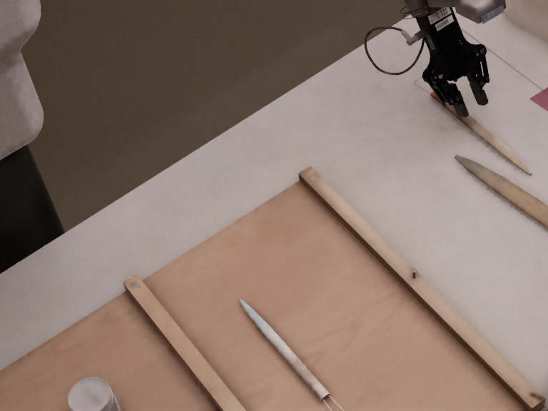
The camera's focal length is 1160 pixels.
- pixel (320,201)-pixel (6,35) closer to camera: pixel (6,35)
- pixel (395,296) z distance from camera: 1.42 metres
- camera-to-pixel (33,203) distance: 1.54 metres
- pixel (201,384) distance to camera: 1.36 metres
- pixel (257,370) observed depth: 1.37 metres
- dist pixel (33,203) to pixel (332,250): 0.41 metres
